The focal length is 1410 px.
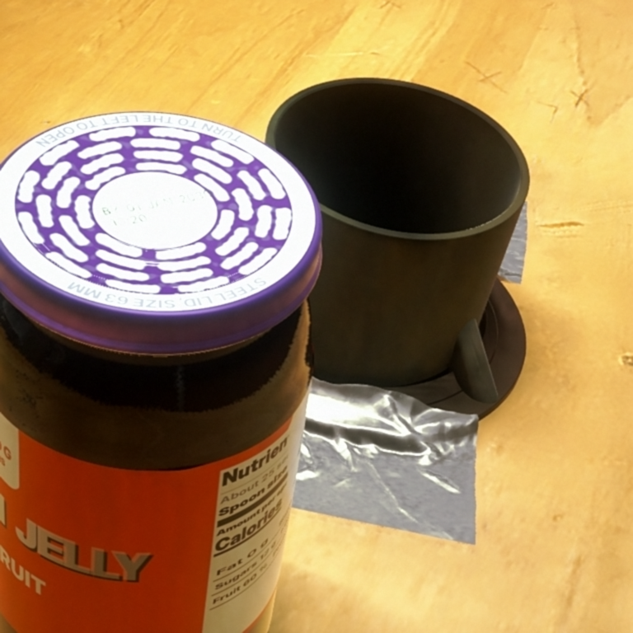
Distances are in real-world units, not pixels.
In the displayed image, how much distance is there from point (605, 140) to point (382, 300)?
19.3 cm

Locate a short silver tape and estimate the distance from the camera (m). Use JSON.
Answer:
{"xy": [422, 476], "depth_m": 0.407}

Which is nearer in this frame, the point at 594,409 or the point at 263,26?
the point at 594,409

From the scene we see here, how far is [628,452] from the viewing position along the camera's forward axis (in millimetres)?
426

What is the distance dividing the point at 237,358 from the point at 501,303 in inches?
8.33

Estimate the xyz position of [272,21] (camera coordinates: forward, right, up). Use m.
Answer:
(0.587, -0.018, 0.123)

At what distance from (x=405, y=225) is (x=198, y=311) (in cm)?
22.8

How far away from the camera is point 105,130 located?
11.37 inches

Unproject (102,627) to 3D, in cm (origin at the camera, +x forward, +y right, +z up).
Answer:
(30.4, -4.6, -6.7)

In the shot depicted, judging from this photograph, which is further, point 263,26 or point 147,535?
point 263,26

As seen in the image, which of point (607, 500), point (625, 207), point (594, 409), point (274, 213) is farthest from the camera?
point (625, 207)

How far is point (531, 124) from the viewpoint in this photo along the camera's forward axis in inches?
21.82

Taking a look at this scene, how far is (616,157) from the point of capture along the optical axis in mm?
544

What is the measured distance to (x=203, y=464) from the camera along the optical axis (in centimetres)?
27.4

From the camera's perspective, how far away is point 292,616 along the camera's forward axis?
1.200 ft

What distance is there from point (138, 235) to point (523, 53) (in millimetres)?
362

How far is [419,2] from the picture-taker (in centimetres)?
61.5

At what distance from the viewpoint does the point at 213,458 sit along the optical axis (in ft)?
0.90
